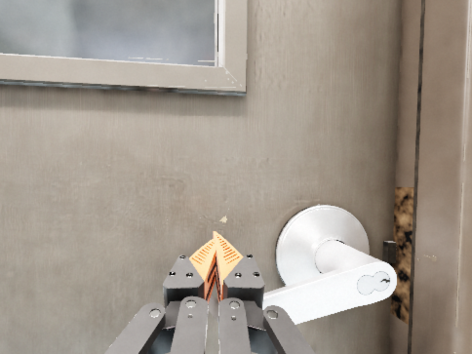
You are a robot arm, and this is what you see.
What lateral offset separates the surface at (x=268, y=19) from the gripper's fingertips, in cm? 4.7 centimeters right
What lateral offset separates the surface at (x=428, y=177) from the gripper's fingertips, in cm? 16.3 centimeters right
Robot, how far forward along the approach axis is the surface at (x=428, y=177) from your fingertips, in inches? 0.8 inches
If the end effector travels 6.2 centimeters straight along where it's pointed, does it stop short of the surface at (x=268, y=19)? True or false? True
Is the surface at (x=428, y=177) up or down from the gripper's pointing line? Up
